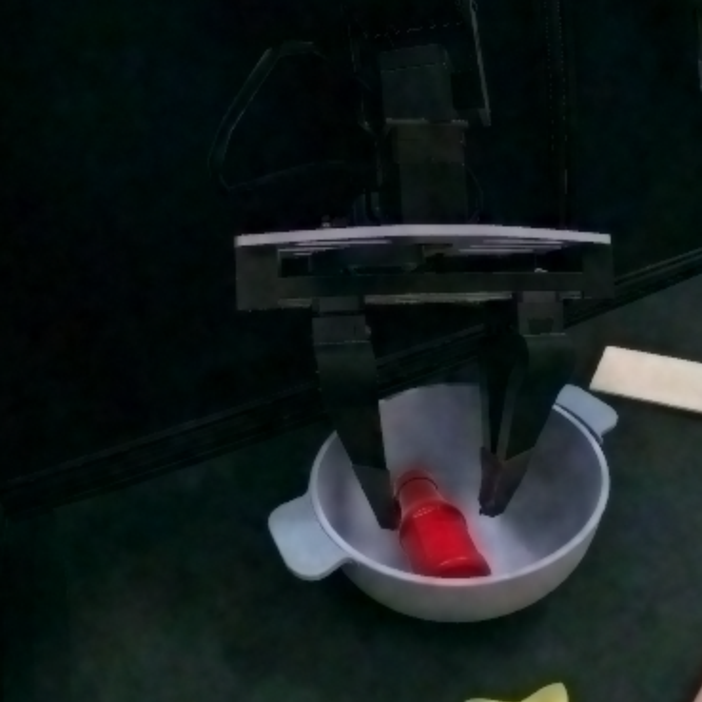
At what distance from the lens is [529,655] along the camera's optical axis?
0.176 metres

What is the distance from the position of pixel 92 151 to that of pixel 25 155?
0.037 meters

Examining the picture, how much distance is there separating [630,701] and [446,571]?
0.090m

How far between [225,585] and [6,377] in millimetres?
174

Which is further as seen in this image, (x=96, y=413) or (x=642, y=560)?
(x=96, y=413)

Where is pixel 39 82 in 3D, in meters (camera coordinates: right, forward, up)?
(-0.161, 0.216, 0.136)

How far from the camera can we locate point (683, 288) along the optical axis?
443mm

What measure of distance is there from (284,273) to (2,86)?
197 millimetres

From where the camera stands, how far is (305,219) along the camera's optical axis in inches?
12.12

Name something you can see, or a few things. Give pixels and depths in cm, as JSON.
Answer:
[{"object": "white toy cleaver", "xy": [651, 385], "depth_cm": 30.7}, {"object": "red toy", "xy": [455, 556], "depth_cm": 17.6}]

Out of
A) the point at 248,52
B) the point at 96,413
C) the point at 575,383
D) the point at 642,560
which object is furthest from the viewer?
the point at 575,383

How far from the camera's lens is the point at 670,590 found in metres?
0.185

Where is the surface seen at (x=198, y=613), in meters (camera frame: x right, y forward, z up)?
(-0.070, 0.215, -0.119)

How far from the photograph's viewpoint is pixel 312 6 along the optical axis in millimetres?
256

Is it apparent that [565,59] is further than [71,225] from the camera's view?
Yes

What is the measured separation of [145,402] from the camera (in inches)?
12.24

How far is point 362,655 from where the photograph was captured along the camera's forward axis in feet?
0.621

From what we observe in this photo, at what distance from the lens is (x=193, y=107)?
0.255 meters
